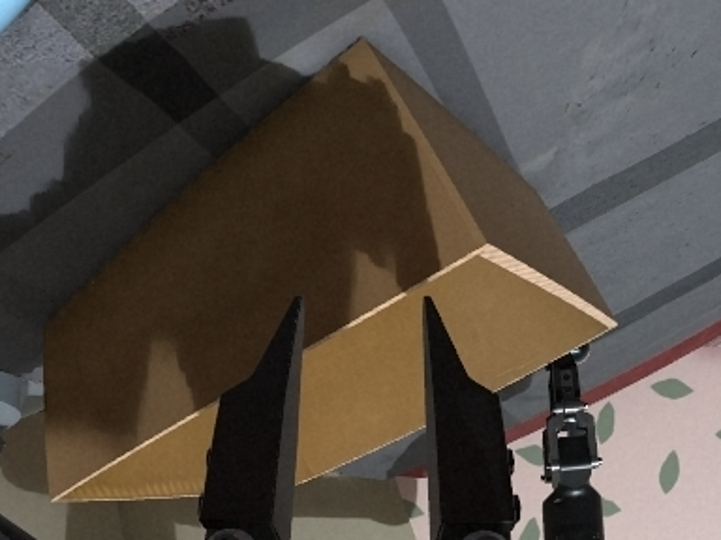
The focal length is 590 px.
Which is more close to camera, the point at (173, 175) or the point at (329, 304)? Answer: The point at (329, 304)
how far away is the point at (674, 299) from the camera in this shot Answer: About 0.689 m
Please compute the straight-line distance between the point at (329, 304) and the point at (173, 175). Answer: About 0.129 m
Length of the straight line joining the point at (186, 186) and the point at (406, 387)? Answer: About 0.225 m
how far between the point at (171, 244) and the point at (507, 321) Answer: About 0.229 m
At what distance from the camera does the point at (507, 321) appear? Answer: About 0.397 m
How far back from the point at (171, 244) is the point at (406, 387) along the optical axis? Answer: About 0.135 m
